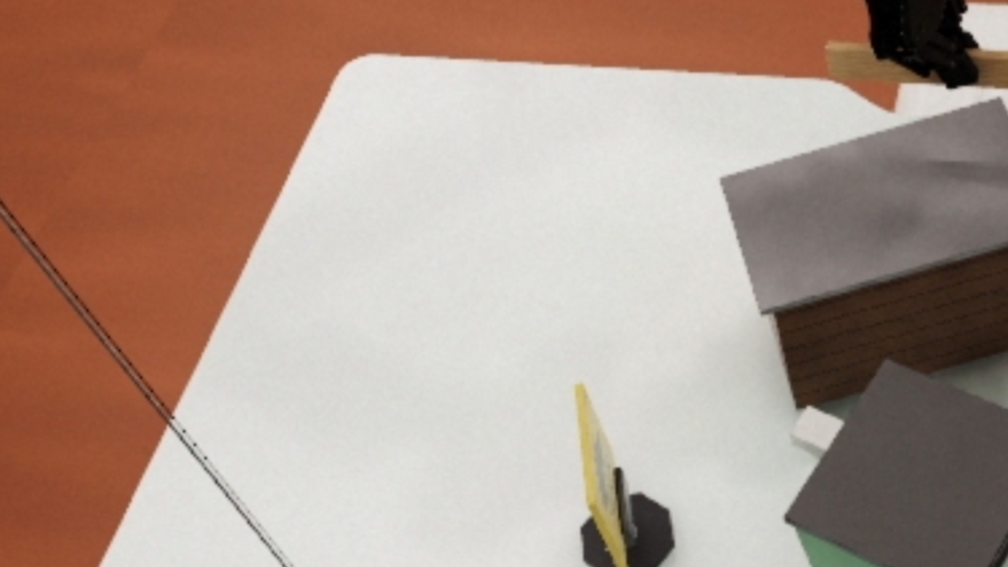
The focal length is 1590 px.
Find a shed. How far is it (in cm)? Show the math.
Pixel: (966, 197)
Opposite edges: (870, 134), (938, 370)
Size in pixels = √((938 − 870)² + (370 − 134)²) = 246 px
Real size ≈ 15.4 cm
Distance from the camera = focal length × real size / size in pixels = 1590 × 15.4 / 246 = 99.5 cm
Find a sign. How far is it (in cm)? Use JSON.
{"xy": [600, 479], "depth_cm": 89.0}
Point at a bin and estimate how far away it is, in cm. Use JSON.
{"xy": [920, 522], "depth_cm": 80.6}
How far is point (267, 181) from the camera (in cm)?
225.8
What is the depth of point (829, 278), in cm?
90.0
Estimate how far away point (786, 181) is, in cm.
94.6
